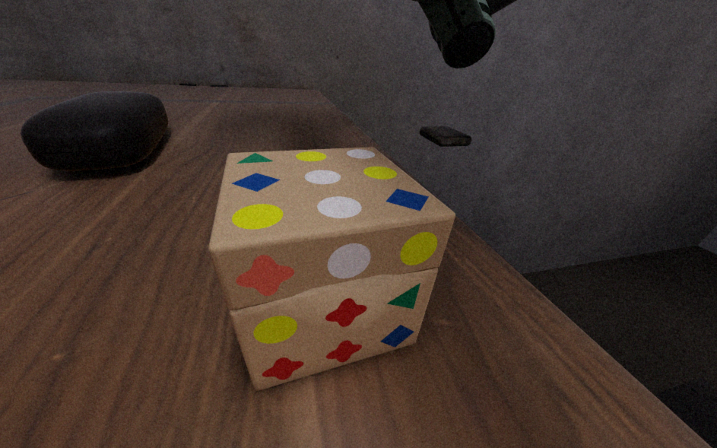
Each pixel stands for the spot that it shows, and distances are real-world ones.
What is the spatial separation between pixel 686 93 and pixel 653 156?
26.2 cm

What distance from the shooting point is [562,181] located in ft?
3.746

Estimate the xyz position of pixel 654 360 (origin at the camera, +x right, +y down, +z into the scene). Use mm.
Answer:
(1195, 551, 1052)

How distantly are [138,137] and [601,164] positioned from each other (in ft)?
5.130

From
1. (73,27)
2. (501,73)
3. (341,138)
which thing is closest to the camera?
(341,138)

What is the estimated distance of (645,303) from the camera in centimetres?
131.6

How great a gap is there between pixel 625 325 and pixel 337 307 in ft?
5.640

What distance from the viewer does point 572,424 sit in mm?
77

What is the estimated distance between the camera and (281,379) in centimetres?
7.8

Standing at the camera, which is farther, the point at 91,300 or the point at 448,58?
the point at 448,58

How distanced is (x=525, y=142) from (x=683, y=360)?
1111mm

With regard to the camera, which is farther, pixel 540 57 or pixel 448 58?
pixel 540 57

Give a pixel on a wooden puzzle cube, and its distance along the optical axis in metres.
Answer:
(335,265), 0.060 metres

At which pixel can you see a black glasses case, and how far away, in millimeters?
[109,128], 179 millimeters

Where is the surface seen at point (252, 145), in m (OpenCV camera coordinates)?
(-0.114, -0.083, 0.277)

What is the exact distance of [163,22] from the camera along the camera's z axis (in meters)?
0.571

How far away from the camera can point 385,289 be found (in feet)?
0.233

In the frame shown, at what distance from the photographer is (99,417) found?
0.070 m

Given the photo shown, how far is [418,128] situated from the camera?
0.848 m
